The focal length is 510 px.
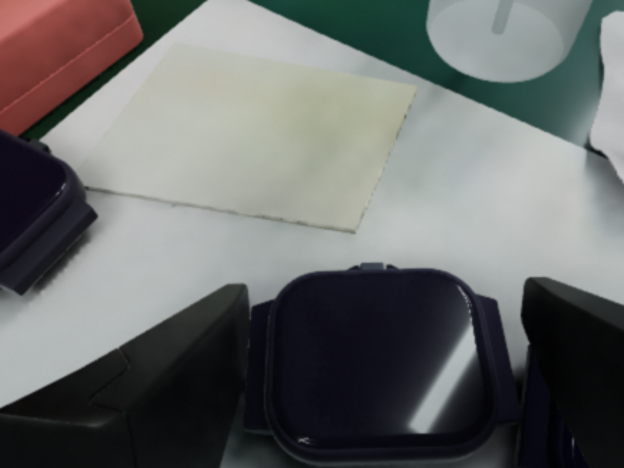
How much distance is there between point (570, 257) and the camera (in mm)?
141

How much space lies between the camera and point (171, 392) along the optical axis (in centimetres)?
6.7

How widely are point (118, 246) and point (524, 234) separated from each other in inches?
4.63

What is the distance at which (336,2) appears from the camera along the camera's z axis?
0.21 m

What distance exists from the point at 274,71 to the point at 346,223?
7.1 centimetres

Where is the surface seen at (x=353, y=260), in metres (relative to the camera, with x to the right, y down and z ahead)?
(0.012, 0.007, 0.145)

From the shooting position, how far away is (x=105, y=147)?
0.17 meters

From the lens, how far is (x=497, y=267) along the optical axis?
14.1cm

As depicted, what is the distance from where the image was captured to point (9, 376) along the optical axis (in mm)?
133

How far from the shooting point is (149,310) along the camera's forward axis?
14.1 centimetres

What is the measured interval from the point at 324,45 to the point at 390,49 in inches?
1.04

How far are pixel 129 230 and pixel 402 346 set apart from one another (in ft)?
0.29

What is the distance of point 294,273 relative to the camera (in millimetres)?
144

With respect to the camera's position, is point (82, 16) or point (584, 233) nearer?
point (584, 233)

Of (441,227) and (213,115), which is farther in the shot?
(213,115)

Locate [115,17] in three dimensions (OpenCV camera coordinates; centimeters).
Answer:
(-7.9, -8.8, 20.7)
